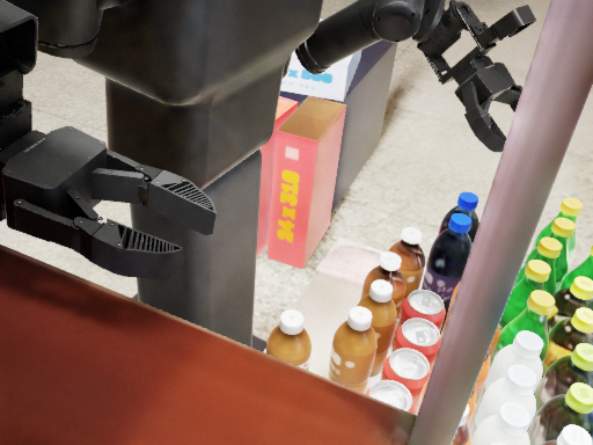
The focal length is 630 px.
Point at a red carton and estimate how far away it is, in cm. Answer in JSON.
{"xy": [312, 202], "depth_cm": 185.3}
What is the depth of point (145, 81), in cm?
65.8
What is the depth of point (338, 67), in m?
1.867
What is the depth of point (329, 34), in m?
1.054
